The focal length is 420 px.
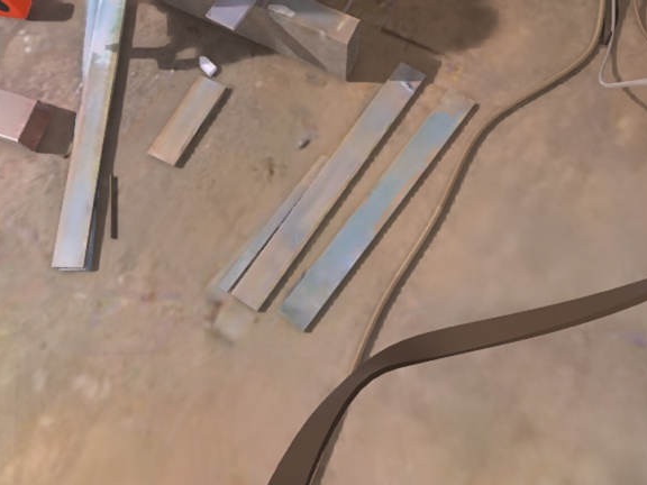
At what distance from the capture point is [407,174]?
0.650 m

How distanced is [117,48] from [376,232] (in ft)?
1.771

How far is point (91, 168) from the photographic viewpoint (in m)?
0.660

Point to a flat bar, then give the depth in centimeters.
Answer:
(90,152), 66.6 centimeters

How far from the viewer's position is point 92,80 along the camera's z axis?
69.4 cm

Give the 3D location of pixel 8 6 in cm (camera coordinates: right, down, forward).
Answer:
(-53.6, -40.3, 70.5)

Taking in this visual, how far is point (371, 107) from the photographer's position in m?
0.676

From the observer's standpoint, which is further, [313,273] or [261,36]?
[261,36]

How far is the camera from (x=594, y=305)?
0.249 metres

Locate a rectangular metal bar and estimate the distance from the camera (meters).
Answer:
(8, 113), 0.653 meters

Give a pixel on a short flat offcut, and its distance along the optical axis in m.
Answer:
[163, 145], 0.670 m

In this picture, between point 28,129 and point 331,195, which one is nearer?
point 331,195

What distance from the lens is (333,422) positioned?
24.8 centimetres

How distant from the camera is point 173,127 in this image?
2.219 ft

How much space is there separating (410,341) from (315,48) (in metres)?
0.509

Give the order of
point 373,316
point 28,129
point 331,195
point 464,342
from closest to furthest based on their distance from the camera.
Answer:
1. point 464,342
2. point 373,316
3. point 331,195
4. point 28,129

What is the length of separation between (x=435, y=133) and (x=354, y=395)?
1.666 feet

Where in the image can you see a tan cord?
(365, 339)

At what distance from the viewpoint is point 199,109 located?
68.2cm

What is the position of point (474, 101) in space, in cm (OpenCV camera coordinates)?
(24.4, -22.7, 67.4)

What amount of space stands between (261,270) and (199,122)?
0.871 ft
